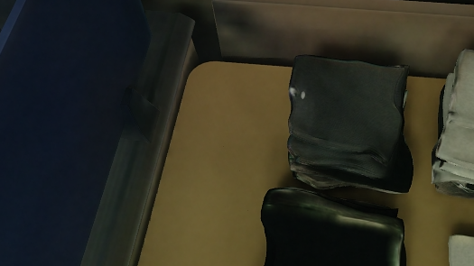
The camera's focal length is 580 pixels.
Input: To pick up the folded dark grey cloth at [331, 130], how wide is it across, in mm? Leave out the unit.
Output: 144
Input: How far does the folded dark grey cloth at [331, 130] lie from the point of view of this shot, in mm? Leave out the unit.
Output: 744
